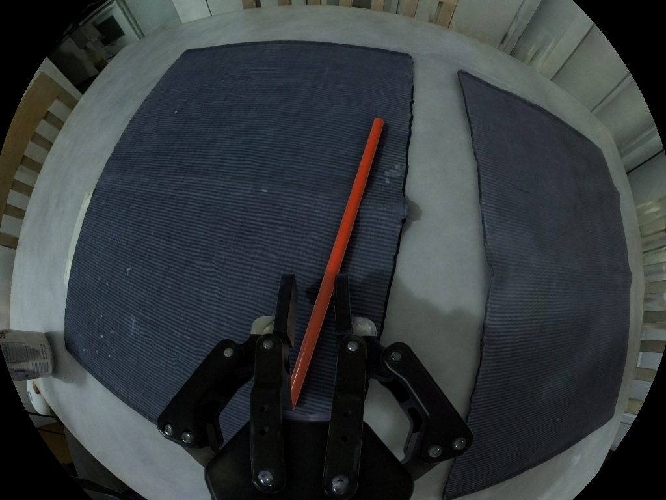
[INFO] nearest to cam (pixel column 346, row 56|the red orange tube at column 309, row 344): The red orange tube at column 309, row 344
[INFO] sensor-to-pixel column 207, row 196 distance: 6.6 in
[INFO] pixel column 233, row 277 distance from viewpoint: 6.1 in
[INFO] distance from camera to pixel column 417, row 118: 7.4 in
